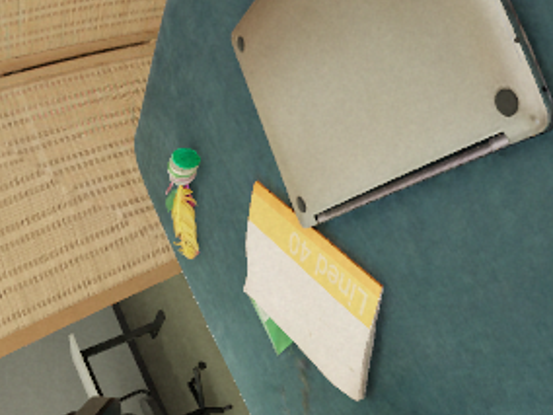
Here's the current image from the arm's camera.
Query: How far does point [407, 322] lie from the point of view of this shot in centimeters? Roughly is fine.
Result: Relative to the camera, point [407, 322] sits at a depth of 47cm.
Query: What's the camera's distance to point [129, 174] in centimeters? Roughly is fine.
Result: The distance from the camera to point [129, 174] is 114cm.
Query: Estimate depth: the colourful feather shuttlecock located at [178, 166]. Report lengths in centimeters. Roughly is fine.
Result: Along the camera's viewing axis, the colourful feather shuttlecock located at [178, 166] is 75cm out.
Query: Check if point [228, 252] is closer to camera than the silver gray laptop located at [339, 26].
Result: no
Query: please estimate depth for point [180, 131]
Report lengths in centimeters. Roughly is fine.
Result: The distance from the camera to point [180, 131] is 79cm.
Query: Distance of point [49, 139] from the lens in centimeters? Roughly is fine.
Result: The z-distance from the camera to point [49, 139] is 107cm.
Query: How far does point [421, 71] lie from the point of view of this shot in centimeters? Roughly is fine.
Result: The scene depth at point [421, 71] is 36cm.
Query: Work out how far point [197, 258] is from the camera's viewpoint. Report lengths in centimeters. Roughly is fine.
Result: Point [197, 258] has a depth from the camera of 88cm.
